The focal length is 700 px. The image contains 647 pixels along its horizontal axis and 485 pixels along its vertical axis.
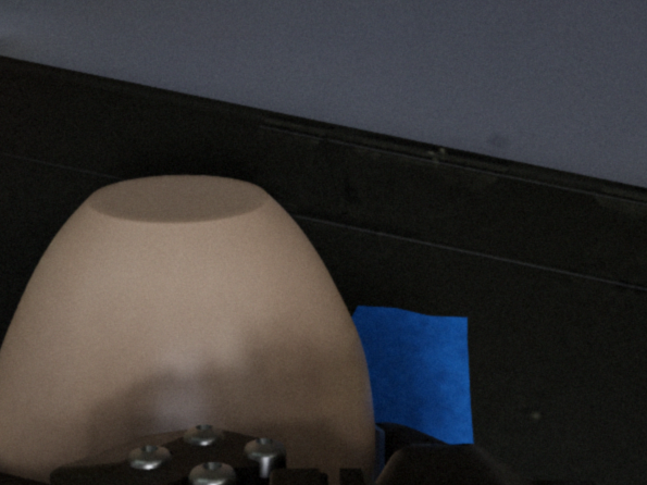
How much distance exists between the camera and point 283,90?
0.894 ft

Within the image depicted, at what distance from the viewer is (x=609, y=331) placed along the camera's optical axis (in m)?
0.217

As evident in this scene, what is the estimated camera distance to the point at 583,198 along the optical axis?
248mm

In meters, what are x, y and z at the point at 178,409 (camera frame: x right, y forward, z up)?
(-0.024, 0.113, -0.027)

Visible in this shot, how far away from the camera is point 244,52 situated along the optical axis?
28.4 cm

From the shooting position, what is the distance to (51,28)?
11.15 inches

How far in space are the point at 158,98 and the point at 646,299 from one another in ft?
0.597

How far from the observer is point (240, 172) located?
242 mm

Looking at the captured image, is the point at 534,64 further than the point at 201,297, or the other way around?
the point at 534,64

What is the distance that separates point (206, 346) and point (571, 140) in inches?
7.83

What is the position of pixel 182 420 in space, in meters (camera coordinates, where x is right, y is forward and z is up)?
(-0.023, 0.113, -0.029)

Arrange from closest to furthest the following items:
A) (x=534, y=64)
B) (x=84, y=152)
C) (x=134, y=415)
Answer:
(x=134, y=415)
(x=84, y=152)
(x=534, y=64)

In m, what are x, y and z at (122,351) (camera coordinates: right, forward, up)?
(-0.033, 0.114, -0.018)

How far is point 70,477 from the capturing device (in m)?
0.085

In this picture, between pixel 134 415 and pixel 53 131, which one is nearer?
pixel 134 415

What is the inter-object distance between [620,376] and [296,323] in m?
0.127

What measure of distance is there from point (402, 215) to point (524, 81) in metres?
0.093

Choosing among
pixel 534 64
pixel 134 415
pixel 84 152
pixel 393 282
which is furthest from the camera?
pixel 534 64

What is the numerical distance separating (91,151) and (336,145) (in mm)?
87

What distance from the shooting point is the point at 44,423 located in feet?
0.376

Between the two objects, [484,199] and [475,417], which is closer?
[475,417]

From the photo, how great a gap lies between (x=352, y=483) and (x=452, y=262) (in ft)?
0.540

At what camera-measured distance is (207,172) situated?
241 mm
